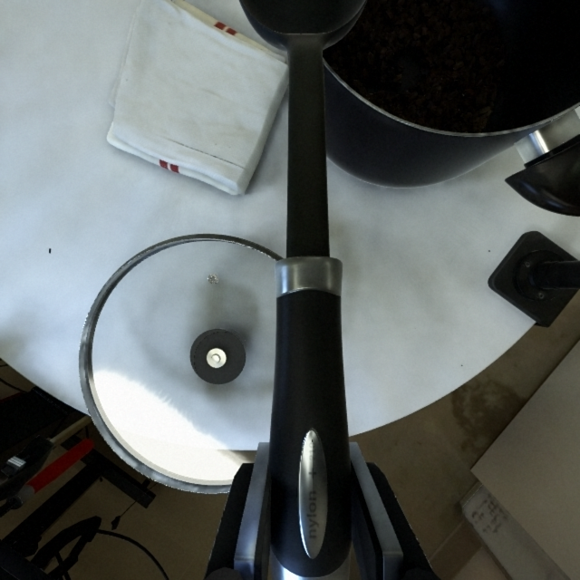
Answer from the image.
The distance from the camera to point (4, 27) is 0.237 metres.
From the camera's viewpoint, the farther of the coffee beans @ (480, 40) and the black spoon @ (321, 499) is the coffee beans.
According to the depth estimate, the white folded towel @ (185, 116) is 0.214 metres from the camera.
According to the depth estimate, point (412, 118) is 0.219 metres from the camera.
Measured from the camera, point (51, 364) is 0.253 metres away.
